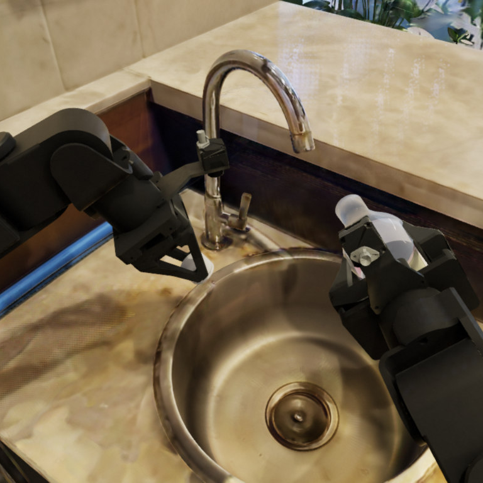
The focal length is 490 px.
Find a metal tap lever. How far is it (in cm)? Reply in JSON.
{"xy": [238, 224], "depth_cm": 73.4}
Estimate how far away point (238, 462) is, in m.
0.679
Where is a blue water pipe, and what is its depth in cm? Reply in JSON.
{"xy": [0, 303], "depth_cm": 65.0}
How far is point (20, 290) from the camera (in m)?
0.669
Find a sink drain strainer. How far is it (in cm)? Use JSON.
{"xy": [300, 407], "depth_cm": 74.3}
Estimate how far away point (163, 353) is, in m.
0.626
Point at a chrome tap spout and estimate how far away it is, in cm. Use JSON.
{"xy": [268, 77], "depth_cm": 50.8}
